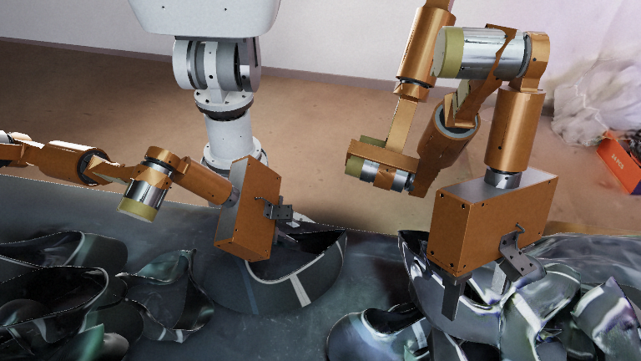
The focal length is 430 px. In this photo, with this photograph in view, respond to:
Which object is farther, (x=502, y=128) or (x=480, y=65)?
(x=502, y=128)

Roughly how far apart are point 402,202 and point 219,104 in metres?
1.340

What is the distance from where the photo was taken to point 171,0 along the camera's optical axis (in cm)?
71.6

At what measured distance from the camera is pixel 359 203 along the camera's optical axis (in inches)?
79.93

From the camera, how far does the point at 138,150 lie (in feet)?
7.535

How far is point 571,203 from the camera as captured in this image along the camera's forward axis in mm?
2067

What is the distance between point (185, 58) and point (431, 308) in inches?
24.84

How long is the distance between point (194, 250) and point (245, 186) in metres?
0.191

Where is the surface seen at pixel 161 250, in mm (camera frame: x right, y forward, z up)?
(-313, 837, -137)

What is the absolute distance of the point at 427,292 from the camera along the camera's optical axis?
24.97 inches

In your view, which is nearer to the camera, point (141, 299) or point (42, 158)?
point (42, 158)

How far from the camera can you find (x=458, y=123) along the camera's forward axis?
0.498m

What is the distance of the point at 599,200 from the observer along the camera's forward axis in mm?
2086

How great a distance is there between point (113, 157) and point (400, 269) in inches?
76.10

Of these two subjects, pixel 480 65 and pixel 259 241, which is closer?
pixel 480 65

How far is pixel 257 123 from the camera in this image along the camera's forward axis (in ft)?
8.290

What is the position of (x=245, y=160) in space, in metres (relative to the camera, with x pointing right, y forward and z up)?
(-0.125, 0.710, 0.033)

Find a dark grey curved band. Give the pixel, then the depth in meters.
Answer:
(229, 290), 0.748 meters
